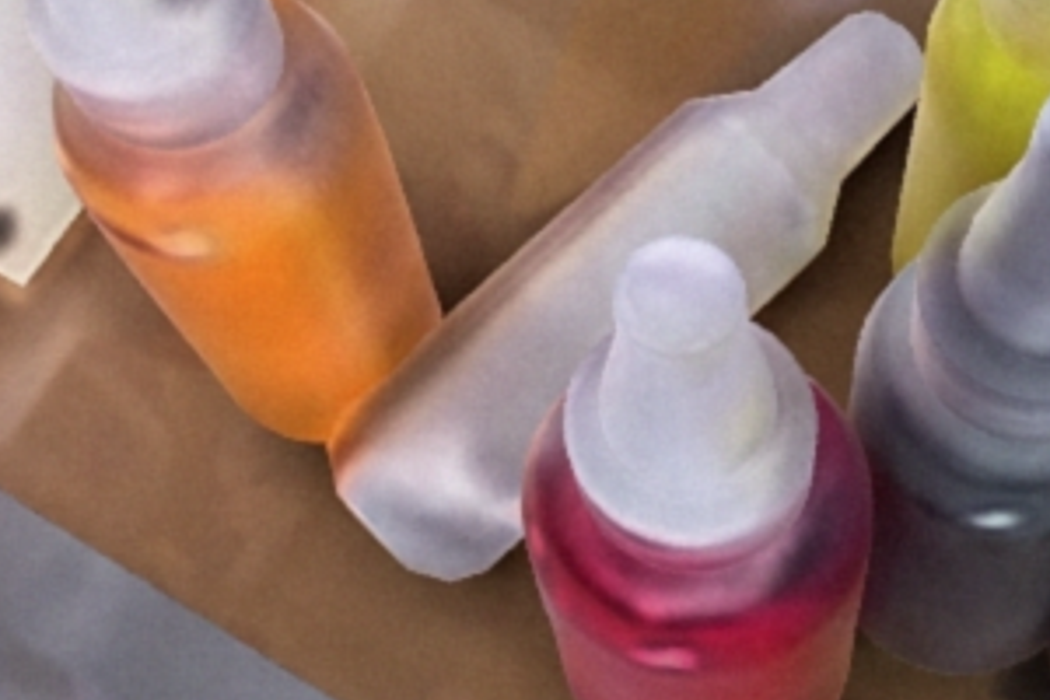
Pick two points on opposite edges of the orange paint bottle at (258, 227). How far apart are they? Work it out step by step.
Actual size ≈ 2.9 cm
Edges: (140, 281), (395, 166)
Size in the image = √((395 − 140)² + (281 − 166)²) = 280 px
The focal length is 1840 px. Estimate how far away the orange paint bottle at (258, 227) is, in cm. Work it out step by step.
Distance from the camera = focal length × actual size ÷ size in the image = 1840 × 2.9 ÷ 280 = 19.1 cm
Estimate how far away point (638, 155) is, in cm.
23.4
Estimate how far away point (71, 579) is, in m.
0.229
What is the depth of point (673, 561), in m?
0.156
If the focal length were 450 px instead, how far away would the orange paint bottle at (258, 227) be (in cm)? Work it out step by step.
Distance from the camera = focal length × actual size ÷ size in the image = 450 × 2.9 ÷ 280 = 4.7 cm
